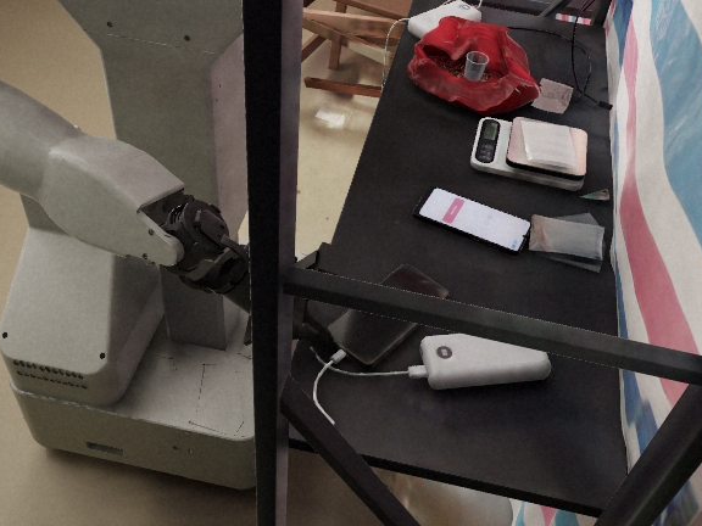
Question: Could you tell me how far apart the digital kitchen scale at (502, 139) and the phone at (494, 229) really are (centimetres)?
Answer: 21.4

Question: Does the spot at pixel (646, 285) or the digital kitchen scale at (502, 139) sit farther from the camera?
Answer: digital kitchen scale at (502, 139)

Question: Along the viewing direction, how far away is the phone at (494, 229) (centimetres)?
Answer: 108.6

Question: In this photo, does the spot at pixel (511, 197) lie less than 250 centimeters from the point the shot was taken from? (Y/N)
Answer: Y

